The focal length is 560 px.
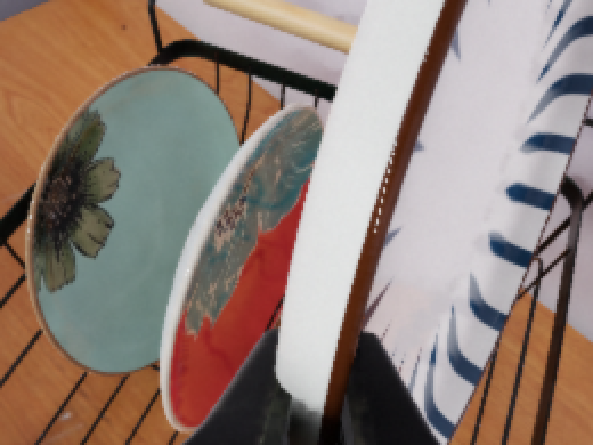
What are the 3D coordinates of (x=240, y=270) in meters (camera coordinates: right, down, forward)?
(-0.036, 0.033, 0.383)

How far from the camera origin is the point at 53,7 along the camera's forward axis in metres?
0.671

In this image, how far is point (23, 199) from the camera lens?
331mm

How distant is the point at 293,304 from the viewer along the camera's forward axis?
0.233 ft

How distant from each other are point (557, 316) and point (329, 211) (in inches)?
11.63

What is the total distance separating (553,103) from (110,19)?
0.577 m

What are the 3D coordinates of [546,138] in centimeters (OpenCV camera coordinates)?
(10.2, -3.4, 22.4)

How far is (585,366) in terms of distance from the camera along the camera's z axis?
1.483ft

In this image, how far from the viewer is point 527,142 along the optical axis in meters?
0.206

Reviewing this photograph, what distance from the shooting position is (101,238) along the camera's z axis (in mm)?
349

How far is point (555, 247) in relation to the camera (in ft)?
1.445

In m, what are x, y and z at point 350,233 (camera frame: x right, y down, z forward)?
(0.006, 0.001, 0.063)

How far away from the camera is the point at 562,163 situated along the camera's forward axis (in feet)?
0.753

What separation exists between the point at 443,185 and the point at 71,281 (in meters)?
0.264

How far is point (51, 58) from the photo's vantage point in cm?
62.4
